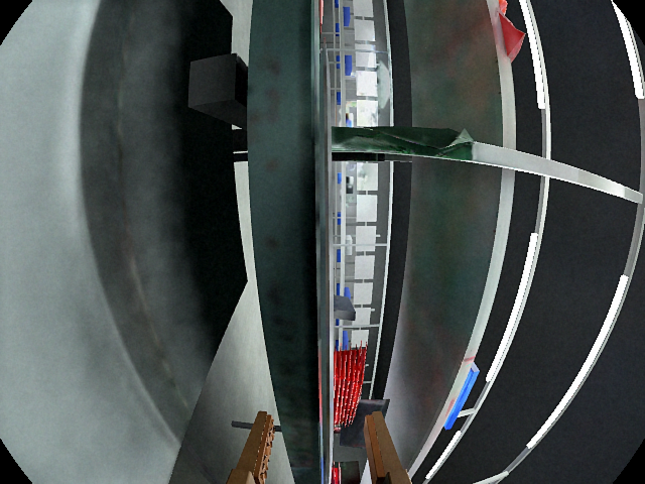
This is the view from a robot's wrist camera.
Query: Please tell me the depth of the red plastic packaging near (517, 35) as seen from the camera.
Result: 34 centimetres
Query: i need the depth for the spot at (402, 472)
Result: 6 centimetres
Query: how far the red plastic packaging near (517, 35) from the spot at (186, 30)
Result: 66 centimetres
